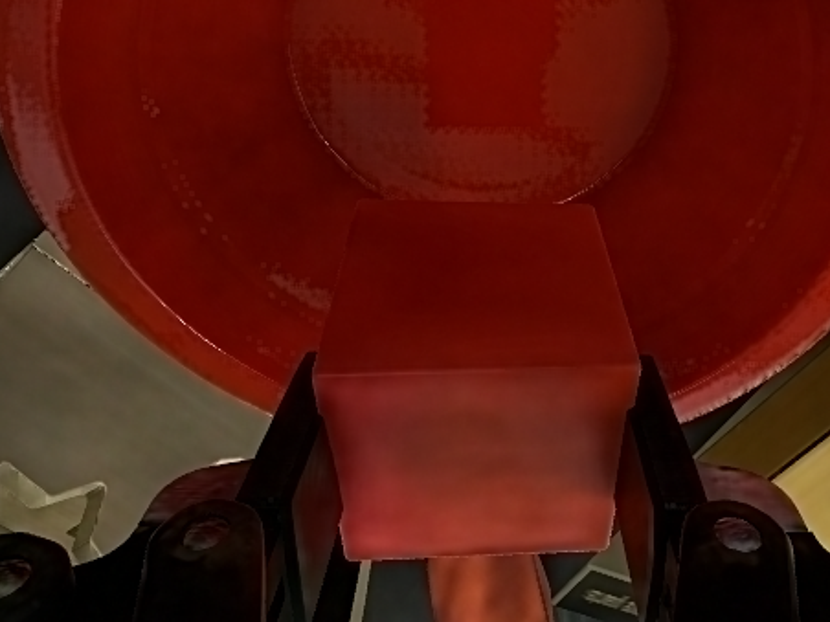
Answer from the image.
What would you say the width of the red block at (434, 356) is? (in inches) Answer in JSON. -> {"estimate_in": 1.8}
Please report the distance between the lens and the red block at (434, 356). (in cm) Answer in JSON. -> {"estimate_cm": 10.4}
